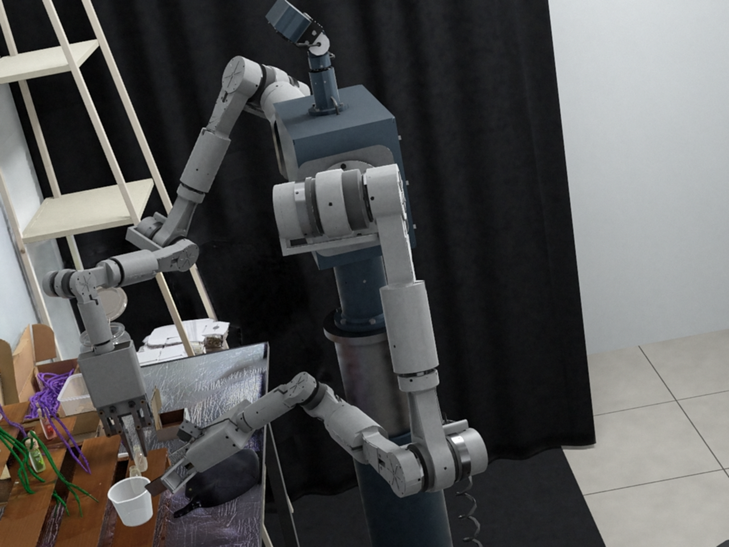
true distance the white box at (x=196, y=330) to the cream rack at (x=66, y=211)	0.48m
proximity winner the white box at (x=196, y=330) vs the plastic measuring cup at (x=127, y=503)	The plastic measuring cup
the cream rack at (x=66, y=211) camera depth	2.66m
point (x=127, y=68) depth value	2.76m
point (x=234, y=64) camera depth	2.07m
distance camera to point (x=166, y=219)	2.13m
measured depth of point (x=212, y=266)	2.96m
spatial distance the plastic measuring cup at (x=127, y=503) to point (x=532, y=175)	1.56m
